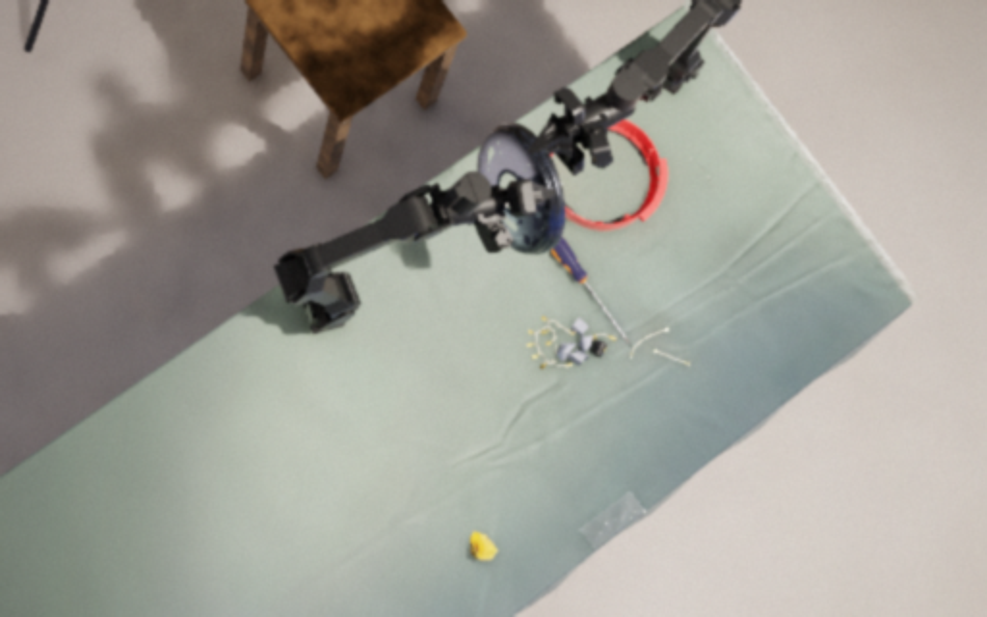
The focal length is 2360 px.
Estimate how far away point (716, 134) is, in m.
4.639
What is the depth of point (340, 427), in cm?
437.8
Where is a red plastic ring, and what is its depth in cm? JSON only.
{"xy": [644, 213], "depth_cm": 452.9}
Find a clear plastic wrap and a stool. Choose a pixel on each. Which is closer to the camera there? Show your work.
Clear plastic wrap: at (608, 527), depth ~ 439.2 cm
Stool: at (330, 60), depth ~ 491.4 cm
Compare the depths: 439.2 < 491.4
Answer: clear plastic wrap
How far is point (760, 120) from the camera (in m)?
4.660
